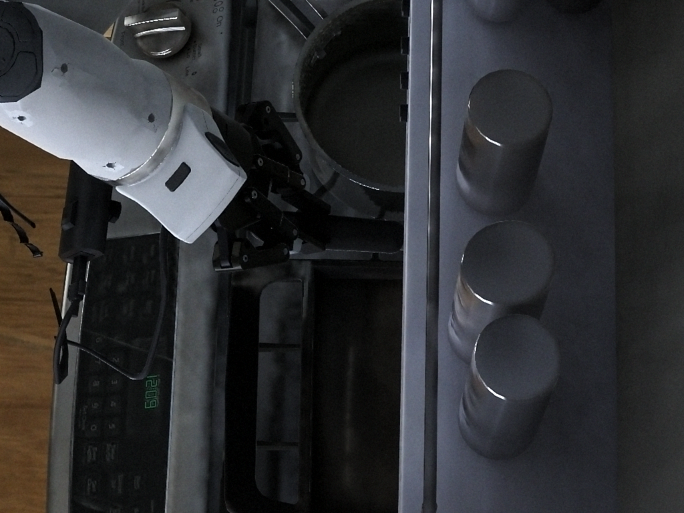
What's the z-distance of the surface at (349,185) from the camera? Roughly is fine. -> 1.9 m
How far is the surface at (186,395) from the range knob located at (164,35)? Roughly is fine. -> 0.3 m
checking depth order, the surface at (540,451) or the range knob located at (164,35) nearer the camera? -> the surface at (540,451)
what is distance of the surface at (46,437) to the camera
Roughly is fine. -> 2.9 m
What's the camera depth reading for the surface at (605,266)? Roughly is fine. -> 1.1 m
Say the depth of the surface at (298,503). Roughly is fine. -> 1.8 m
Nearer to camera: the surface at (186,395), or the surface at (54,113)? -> the surface at (54,113)
